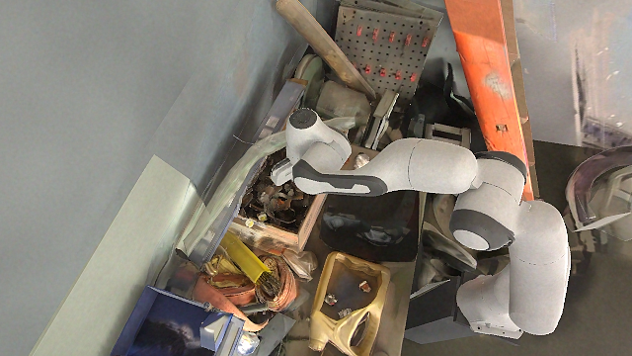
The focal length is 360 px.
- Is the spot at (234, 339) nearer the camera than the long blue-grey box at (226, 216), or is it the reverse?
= spot at (234, 339)
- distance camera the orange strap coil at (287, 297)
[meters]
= 1.128
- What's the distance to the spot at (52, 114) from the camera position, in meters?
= 0.488
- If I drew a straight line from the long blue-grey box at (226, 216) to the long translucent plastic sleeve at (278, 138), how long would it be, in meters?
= 0.274
